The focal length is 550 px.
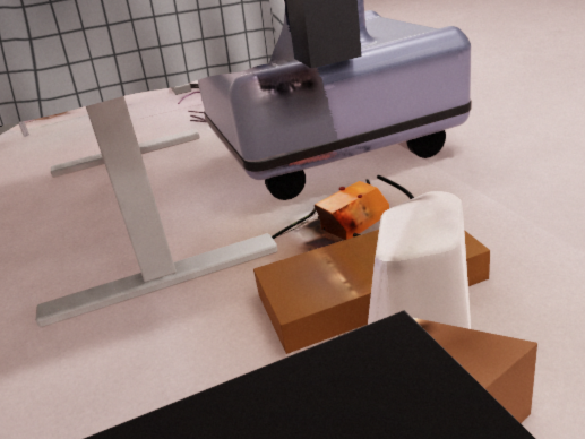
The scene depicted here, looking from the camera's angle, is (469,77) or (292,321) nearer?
(292,321)

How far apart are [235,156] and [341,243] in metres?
0.50

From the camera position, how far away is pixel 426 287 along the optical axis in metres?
0.90

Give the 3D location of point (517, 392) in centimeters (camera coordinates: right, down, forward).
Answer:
(33.2, 25.5, 81.8)

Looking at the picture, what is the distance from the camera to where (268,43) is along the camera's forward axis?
3.121 feet

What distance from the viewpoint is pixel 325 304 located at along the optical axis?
106.8 cm

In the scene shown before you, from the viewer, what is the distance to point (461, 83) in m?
1.60

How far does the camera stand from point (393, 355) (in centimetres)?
47.8

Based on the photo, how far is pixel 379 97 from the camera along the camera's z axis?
60.14 inches

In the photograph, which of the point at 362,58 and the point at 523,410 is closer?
the point at 523,410

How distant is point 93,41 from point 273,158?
69.2 cm

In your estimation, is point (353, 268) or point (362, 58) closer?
point (353, 268)

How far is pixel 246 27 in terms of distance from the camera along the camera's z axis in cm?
92.7

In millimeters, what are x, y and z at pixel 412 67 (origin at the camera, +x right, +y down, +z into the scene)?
(331, -421, 1523)

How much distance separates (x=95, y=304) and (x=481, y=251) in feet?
2.88

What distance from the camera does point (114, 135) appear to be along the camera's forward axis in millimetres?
1135

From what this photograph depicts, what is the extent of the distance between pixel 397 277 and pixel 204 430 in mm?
523
